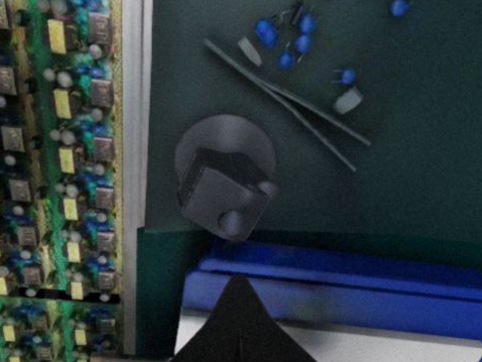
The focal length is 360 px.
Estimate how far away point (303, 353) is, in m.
0.065
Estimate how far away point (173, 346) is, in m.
0.261
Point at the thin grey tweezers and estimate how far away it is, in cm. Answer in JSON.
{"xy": [271, 86], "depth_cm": 17.0}
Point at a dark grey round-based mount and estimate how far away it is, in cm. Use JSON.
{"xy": [217, 171], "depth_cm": 15.1}
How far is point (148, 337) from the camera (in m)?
0.255
